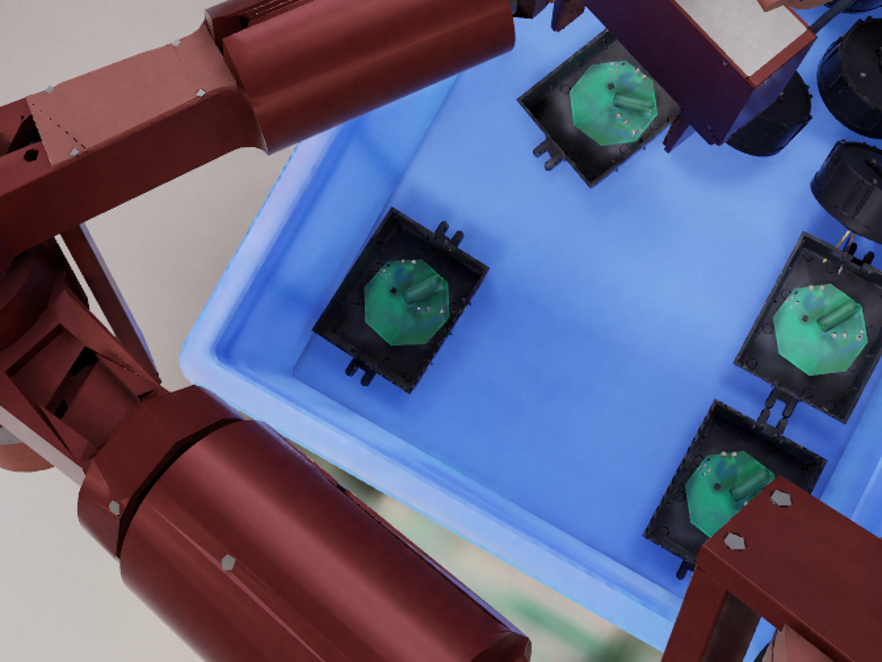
Q: Estimate the black housing at (818, 344)'s real width, not how big it looks in the image. In centimetres, please. Answer in JSON.
A: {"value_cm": 7.3}
Q: depth of the black housing at (818, 344)
In centimetres, please. Answer in JSON.
A: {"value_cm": 91.2}
